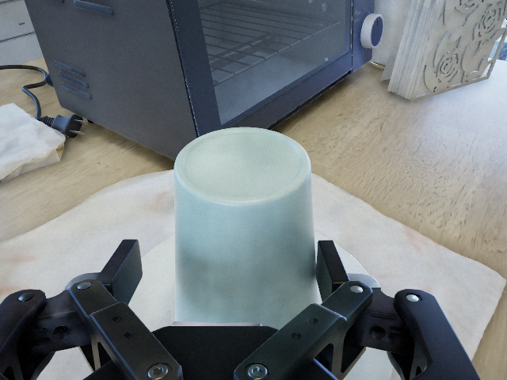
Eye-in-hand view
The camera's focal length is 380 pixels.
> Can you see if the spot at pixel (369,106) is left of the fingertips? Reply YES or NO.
NO
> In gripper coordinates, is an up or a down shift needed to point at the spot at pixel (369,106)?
It's up in the gripper's frame.
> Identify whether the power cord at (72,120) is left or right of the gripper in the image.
It's left for the power cord at (72,120).
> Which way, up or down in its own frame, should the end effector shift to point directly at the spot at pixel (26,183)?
You'd move down.
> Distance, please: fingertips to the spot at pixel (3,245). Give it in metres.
Roughly 0.204 m.
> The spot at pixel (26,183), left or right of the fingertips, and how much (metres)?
It's 0.207 m to the left.
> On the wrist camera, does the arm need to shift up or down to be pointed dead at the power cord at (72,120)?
In the picture, up.
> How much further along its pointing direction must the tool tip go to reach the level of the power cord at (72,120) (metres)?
Roughly 0.250 m.
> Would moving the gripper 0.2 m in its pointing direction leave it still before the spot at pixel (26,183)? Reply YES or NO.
NO
